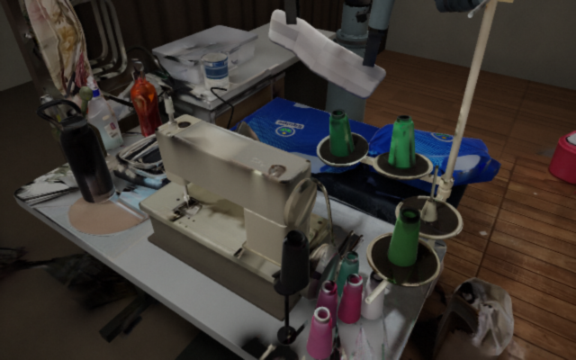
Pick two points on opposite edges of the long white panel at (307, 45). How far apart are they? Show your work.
True size: about 34.2 cm
Edge pixels: (270, 22), (376, 88)
Apparent size = sqrt((376 - 270)^2 + (88 - 22)^2) = 125 px
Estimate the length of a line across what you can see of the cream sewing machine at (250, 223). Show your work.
True size: about 39.7 cm
Edge pixels: (164, 169), (334, 276)
Apparent size = sqrt((334 - 164)^2 + (276 - 169)^2) = 201 px
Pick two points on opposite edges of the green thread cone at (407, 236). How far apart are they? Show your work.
True size: about 3.9 cm
Edge pixels: (392, 234), (418, 238)
Apparent size = sqrt((418 - 392)^2 + (238 - 234)^2) = 26 px
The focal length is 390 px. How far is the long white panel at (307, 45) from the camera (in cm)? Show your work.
Distance from the camera = focal length * true size / apparent size = 390 * 34.2 / 125 = 106.7 cm
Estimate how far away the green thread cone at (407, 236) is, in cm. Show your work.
Distance from the camera = focal length * true size / apparent size = 390 * 3.9 / 26 = 58.5 cm
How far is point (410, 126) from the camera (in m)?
0.759
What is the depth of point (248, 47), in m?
1.612
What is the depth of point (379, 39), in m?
0.935
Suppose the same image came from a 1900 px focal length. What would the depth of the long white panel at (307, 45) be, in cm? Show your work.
Distance from the camera = focal length * true size / apparent size = 1900 * 34.2 / 125 = 519.8 cm
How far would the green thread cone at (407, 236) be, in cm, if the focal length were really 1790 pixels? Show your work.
Distance from the camera = focal length * true size / apparent size = 1790 * 3.9 / 26 = 268.5 cm
